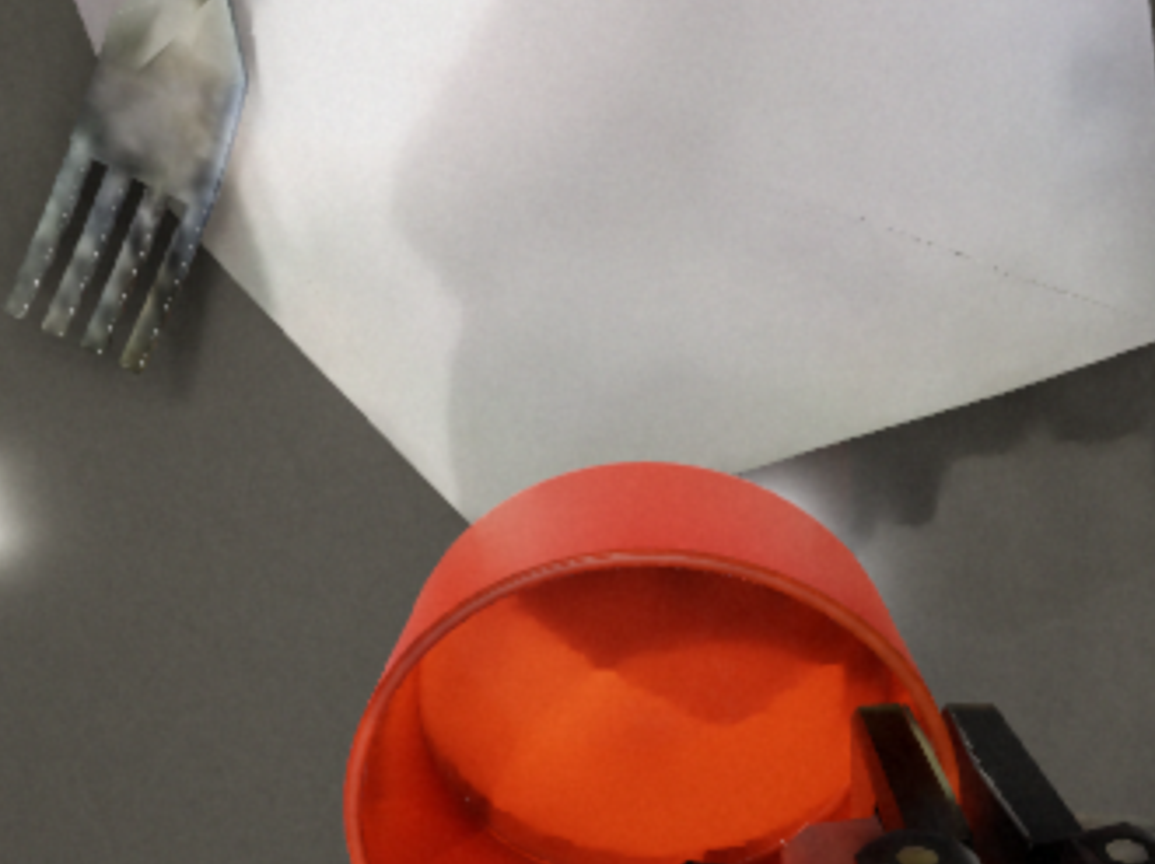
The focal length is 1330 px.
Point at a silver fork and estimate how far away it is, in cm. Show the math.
Position in the image: (152, 64)
Edges: (88, 88), (234, 142)
Span in the image = sqrt((234 - 88)**2 + (142 - 88)**2) = 156 px
Actual span ~ 2.4 cm
Distance from the camera = focal length * actual span / span in the image = 1330 * 2.4 / 156 = 20.5 cm
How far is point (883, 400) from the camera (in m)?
0.22
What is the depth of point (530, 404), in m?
0.23
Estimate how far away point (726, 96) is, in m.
0.21
